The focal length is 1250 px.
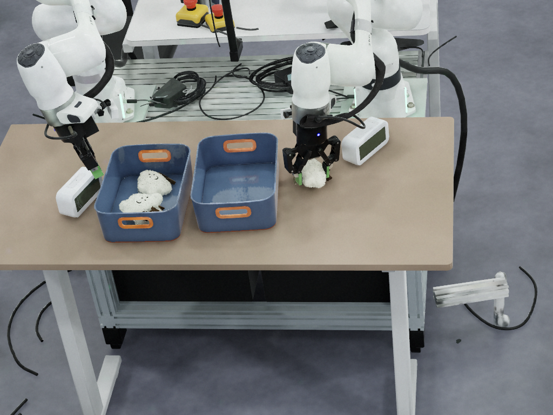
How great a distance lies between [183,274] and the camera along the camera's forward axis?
12.524 feet

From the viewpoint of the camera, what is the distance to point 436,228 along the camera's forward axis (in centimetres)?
288.2

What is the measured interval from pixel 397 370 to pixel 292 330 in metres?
0.667

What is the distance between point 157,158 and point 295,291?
2.792 feet

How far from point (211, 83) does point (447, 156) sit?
3.072 ft

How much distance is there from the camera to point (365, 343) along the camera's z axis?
3894mm

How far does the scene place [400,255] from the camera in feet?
9.248

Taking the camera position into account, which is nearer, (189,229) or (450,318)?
(189,229)

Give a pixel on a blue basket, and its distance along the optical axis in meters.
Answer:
(241, 191), 3.054 meters

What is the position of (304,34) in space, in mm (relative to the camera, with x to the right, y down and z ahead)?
(81, -504, 3647)

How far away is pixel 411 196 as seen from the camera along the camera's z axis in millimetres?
2989

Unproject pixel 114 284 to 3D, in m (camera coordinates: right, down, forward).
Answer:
(-0.502, 0.238, 3.873)

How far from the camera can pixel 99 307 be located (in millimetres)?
3877

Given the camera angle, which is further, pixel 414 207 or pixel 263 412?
pixel 263 412

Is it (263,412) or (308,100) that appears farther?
(263,412)

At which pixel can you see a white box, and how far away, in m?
(354, 142), 3.072 m

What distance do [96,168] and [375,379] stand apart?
4.109 ft

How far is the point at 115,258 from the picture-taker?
291.5 centimetres

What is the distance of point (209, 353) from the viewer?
3.926 meters
